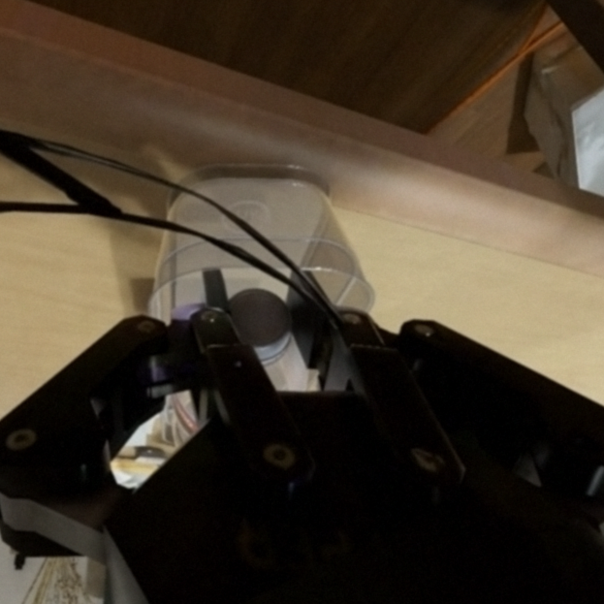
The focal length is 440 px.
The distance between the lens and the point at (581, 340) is 14.7 in.
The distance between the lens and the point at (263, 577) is 2.4 in.
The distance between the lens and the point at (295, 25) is 34.5 in.
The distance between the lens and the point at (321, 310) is 4.9 in.
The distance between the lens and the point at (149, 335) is 4.2 in.
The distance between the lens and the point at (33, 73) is 4.8 in.
